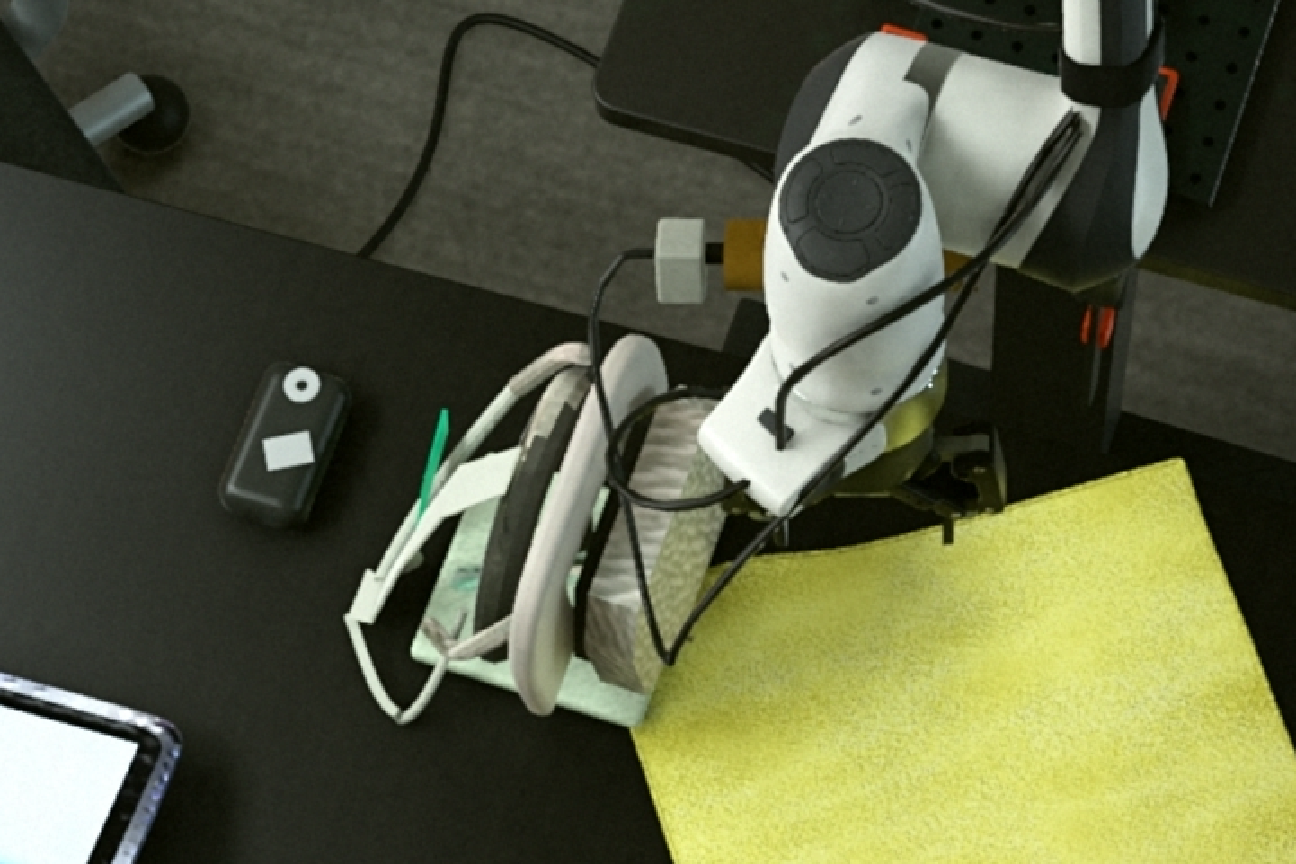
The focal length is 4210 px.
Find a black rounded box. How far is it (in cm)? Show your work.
Position in the image: (274, 433)
Opposite edges: (255, 520), (314, 371)
Span in the image = sqrt((314 - 255)**2 + (520 - 371)**2) = 160 px
Actual span ~ 9.9 cm
Distance from the camera = focal length * actual span / span in the image = 4210 * 9.9 / 160 = 260.5 cm
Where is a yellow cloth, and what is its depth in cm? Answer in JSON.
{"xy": [1038, 712], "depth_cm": 253.7}
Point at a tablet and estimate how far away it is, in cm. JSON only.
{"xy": [44, 794], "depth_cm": 248.2}
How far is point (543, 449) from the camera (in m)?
2.413
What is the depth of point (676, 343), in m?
2.631
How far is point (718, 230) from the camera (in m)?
3.462
